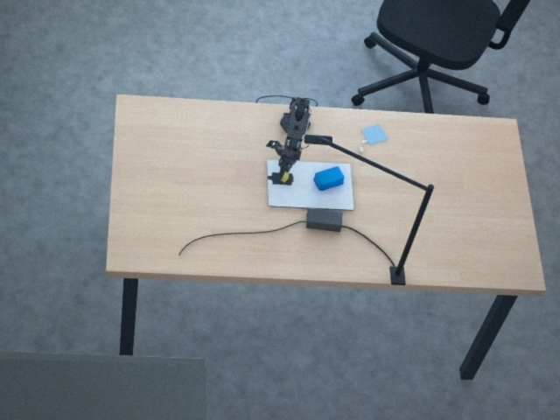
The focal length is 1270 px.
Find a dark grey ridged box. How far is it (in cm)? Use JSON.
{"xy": [334, 219], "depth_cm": 437.3}
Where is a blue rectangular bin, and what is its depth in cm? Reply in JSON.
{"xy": [333, 177], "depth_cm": 447.9}
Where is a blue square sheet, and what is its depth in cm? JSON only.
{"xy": [378, 135], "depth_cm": 466.8}
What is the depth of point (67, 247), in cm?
510.4
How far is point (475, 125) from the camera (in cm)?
475.9
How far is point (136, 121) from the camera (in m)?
4.562
